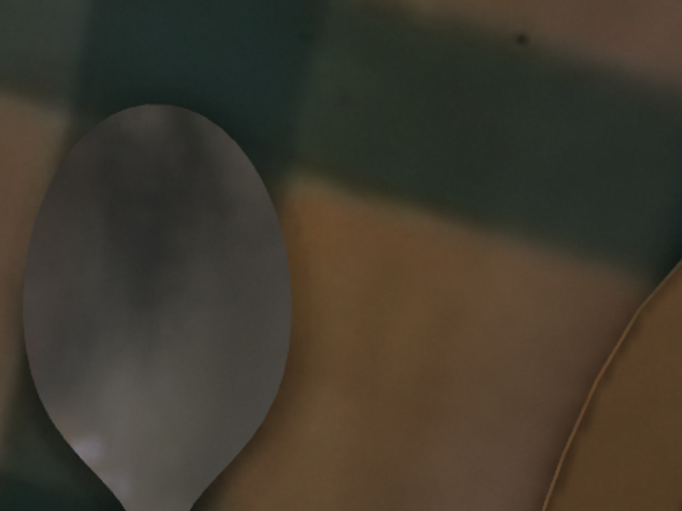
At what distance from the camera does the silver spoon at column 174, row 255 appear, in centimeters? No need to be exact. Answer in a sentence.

Looking through the camera, the silver spoon at column 174, row 255 is about 18 cm away.

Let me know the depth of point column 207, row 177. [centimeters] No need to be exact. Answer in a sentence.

The camera sees point column 207, row 177 at a depth of 17 cm.

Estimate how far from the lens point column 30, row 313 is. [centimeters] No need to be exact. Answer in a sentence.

The range from the camera to point column 30, row 313 is 17 cm.

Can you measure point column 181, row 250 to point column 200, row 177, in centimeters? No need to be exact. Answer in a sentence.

The segment joining point column 181, row 250 and point column 200, row 177 has a length of 1 cm.

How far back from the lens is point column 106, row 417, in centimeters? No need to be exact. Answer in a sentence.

The camera sees point column 106, row 417 at a depth of 17 cm.

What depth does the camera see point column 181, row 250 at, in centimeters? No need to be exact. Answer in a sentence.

The range from the camera to point column 181, row 250 is 18 cm.

